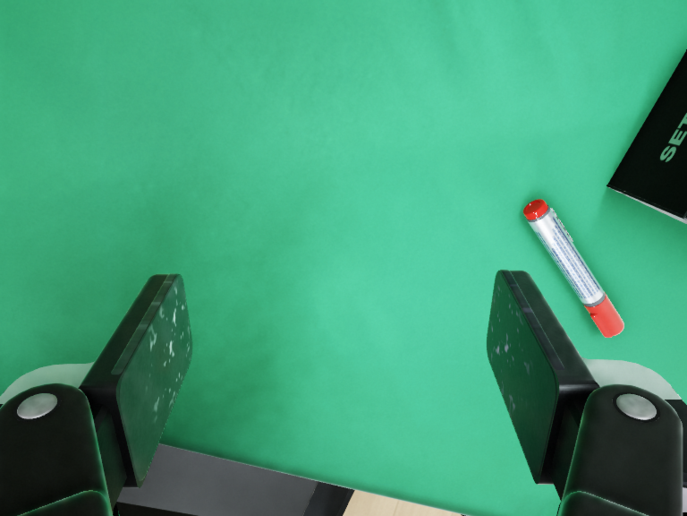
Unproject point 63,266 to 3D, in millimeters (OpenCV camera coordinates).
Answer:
(-178, 5, 352)

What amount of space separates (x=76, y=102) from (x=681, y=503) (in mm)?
341

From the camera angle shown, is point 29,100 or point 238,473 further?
point 238,473

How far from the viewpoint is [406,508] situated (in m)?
1.434

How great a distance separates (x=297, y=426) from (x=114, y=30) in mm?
295

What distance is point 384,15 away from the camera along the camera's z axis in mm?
326

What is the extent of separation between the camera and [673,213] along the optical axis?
1.068ft

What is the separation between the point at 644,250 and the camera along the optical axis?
41.2 cm

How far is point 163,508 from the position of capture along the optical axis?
1.016m

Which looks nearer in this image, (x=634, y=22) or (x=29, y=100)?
(x=29, y=100)

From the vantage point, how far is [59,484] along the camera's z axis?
6.3cm

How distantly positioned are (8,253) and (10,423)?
31.9cm

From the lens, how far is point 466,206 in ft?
1.240

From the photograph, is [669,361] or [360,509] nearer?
[669,361]

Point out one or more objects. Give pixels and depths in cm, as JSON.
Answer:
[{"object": "marker", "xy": [559, 236], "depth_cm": 37.8}]

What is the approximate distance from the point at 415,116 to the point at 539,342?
280 mm

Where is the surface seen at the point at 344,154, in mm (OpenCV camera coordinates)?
(1, -66, 352)

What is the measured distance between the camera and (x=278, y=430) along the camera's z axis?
42.2 centimetres
